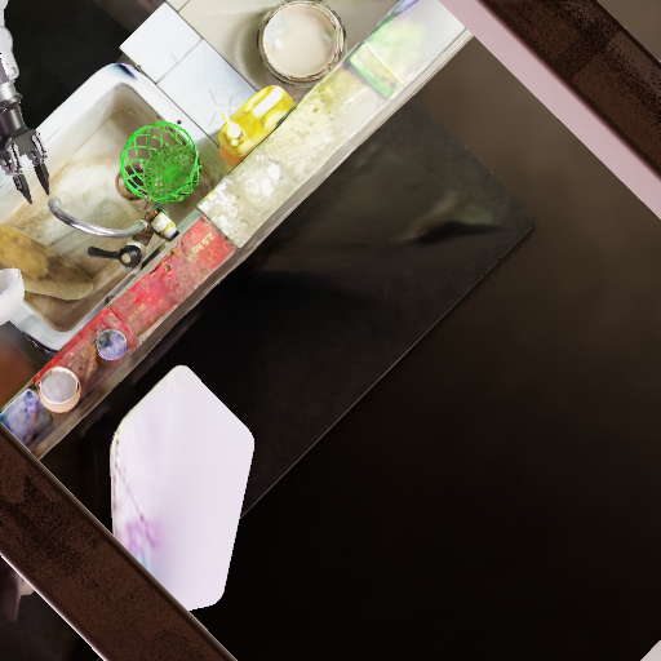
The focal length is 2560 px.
Prompt: Please report the distance between the lens and pixel [544, 385]. Report lengths in metres. Leave out the unit.
Response: 4.60

Prompt: Is pixel [657, 282] more distant from the camera than 2.2 m? Return a boolean.
Response: true

Prompt: Taking 2.1 m as the threshold, is the cream bowl at [296, 50] beyond it from the camera? Return a boolean.
Response: true

